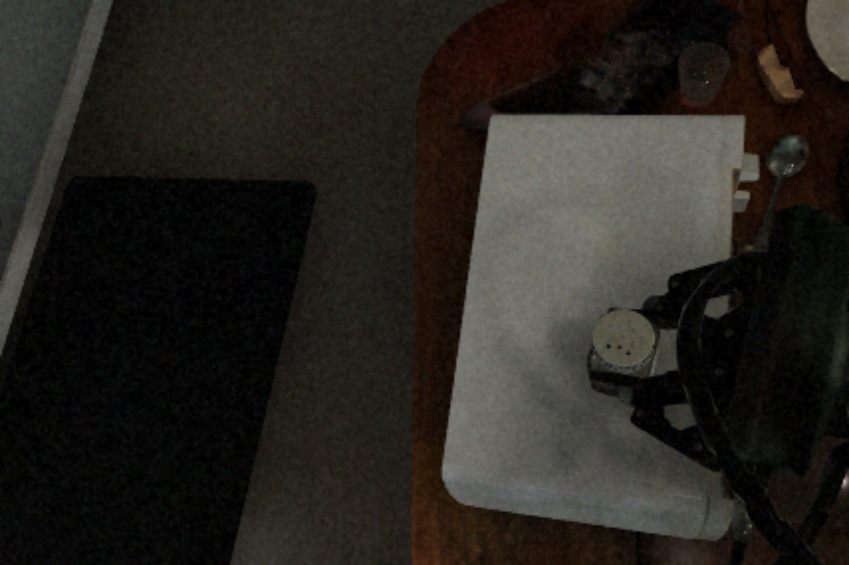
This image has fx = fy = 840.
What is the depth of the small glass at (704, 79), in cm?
92.0
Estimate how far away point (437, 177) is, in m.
1.032
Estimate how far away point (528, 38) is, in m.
1.062
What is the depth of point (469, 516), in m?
0.887
